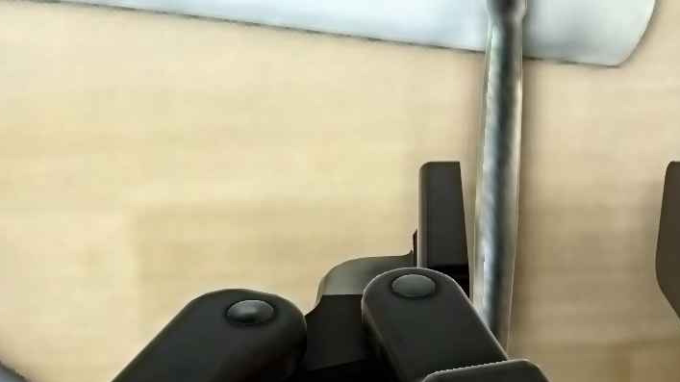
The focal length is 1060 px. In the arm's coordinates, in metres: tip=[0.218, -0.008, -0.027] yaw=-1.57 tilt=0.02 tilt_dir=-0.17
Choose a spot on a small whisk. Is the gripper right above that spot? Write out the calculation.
Small whisk: at (507, 151)
Where the gripper would land: (530, 148)
Error right in the picture ≈ -0.006 m
Error up in the picture ≈ 0.003 m
Picture right, in the arm's axes = (cos(yaw), sin(yaw)) = (cos(-1.57), sin(-1.57)) = (0.001, -1.000)
Picture up, in the arm's axes = (-sin(yaw), cos(yaw)) = (1.000, 0.001)
Move = error right * picture right + error up * picture up = -0.006 * (0.001, -1.000) + 0.003 * (1.000, 0.001) = (0.003, 0.006) m
New position = tip + move = (0.218, -0.008) + (0.003, 0.006) = (0.221, -0.002) m
Length of the move = sqrt(0.003^2 + 0.006^2) = 0.007 m
Lined up (within 0.02 m)? 0.007 < 0.02, so yes
